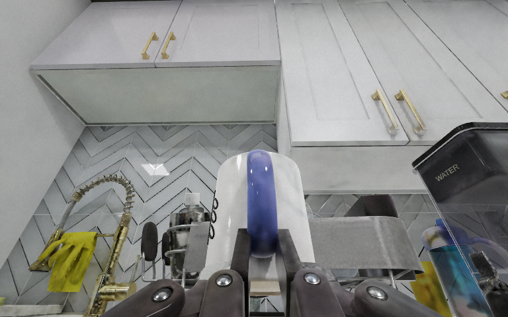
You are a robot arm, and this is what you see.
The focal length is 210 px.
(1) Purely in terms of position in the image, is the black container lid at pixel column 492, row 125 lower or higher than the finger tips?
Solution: higher
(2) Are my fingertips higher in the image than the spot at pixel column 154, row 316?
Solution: yes
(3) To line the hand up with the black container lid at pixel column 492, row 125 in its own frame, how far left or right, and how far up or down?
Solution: right by 34.2 cm, then up by 7.0 cm
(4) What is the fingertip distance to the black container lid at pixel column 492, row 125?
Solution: 40.4 cm
